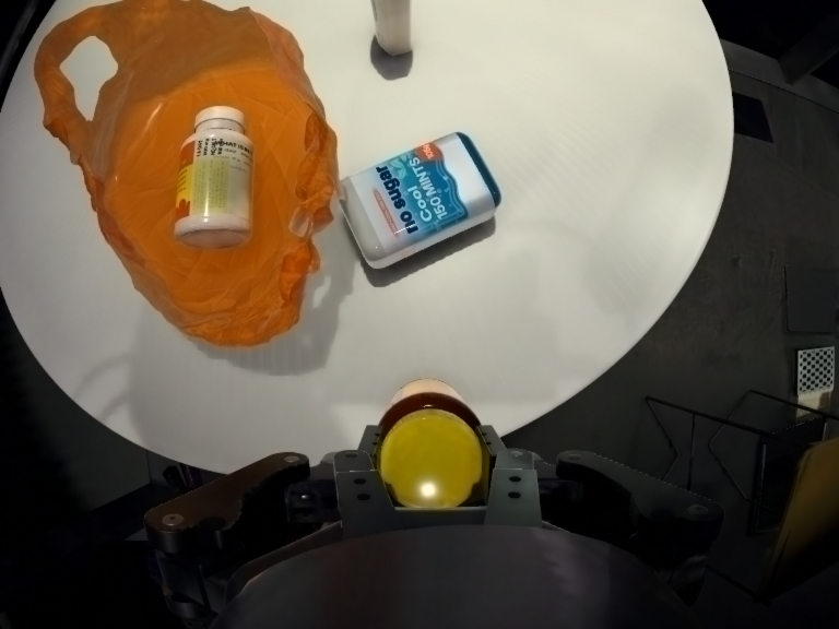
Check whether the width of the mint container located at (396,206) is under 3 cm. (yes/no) No
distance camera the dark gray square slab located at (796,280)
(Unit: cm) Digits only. 127.6
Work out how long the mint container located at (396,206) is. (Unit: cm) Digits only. 9.4
